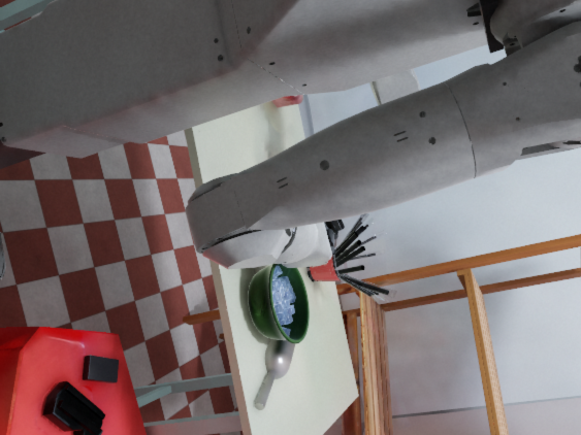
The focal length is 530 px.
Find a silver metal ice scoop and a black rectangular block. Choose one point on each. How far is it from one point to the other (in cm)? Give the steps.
Silver metal ice scoop: at (277, 355), depth ≈ 105.6 cm
Black rectangular block: at (99, 367), depth ≈ 99.8 cm
Difference across the image ≈ 32.6 cm
Depth difference = 105.6 - 99.8 = 5.8 cm
Total distance = √(difference across the image² + depth difference²) = √(32.6² + 5.8²) = 33.1 cm
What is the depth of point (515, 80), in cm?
54.3
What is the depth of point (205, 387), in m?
1.570
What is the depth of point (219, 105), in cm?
77.0
